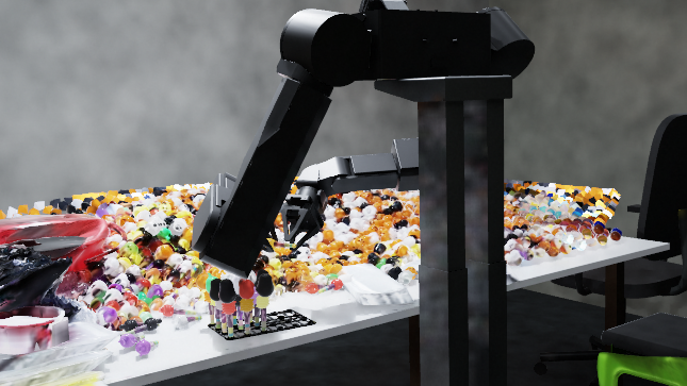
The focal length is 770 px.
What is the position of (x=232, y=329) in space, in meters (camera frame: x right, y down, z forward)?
(-0.223, 0.274, 1.547)

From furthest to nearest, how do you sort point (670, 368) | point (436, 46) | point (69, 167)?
point (69, 167), point (670, 368), point (436, 46)

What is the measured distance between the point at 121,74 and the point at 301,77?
2.335m

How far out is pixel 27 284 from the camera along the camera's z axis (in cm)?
143.2

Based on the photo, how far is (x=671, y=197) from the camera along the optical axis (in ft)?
9.518

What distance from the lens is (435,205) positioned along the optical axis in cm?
131.2

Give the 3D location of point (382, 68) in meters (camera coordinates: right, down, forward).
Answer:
(0.066, -0.210, 1.297)

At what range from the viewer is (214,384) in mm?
3311

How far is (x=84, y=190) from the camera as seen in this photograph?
3.326 m

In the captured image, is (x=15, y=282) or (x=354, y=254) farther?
(x=354, y=254)

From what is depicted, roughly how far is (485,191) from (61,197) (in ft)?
7.911

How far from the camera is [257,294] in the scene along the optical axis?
5.248 ft

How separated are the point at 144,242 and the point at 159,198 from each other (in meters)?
0.382

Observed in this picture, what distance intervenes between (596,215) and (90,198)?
5.317 ft

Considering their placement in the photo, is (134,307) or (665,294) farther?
(665,294)

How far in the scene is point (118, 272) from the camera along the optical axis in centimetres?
183.6

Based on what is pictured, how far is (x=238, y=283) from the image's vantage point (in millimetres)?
1574
